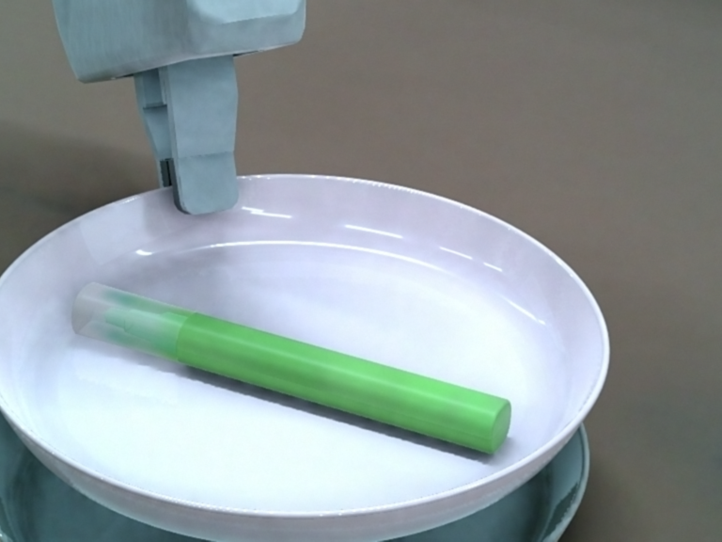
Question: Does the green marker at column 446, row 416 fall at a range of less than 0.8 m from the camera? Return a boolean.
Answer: false

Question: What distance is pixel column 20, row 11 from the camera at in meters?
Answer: roughly 1.306 m

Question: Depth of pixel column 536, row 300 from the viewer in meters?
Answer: roughly 1.035 m

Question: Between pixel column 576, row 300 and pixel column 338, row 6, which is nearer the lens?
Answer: pixel column 576, row 300

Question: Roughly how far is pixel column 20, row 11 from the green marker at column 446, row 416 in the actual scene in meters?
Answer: roughly 0.396 m

